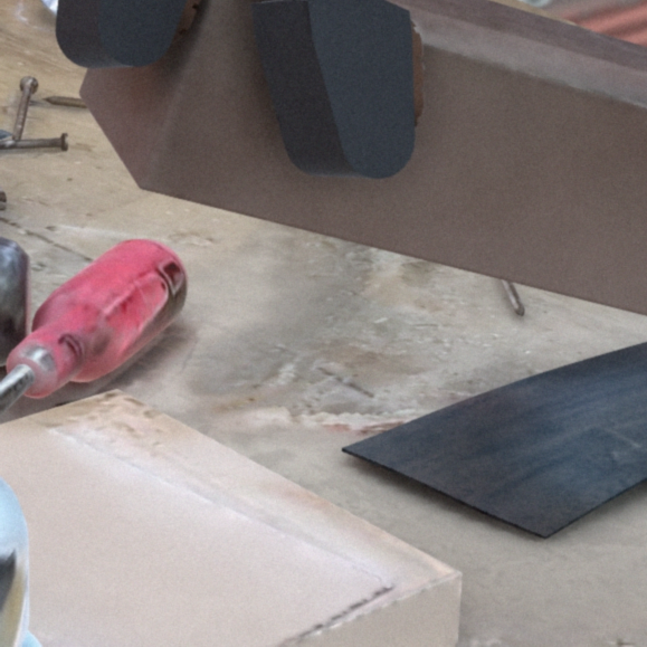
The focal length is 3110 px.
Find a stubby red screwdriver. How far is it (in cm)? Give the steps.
Location: (98, 304)
Edges: (54, 290), (114, 369)
Size in pixels = √((114 - 54)² + (369 - 290)²) = 99 px
Real size ≈ 2.5 cm
Distance = focal length × real size / size in pixels = 3110 × 2.5 / 99 = 78.5 cm
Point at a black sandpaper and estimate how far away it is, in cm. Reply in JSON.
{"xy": [580, 424], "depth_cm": 79.1}
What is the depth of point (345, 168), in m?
0.431
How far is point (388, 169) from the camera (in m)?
0.431
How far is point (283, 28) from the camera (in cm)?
43.2
